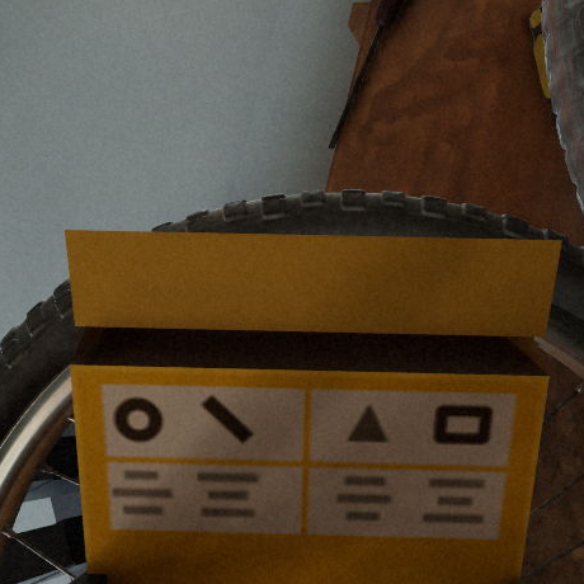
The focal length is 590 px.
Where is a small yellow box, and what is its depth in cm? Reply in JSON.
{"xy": [297, 479], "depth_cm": 8.8}
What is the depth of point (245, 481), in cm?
8.8
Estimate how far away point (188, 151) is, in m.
1.398
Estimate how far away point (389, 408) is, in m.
0.085
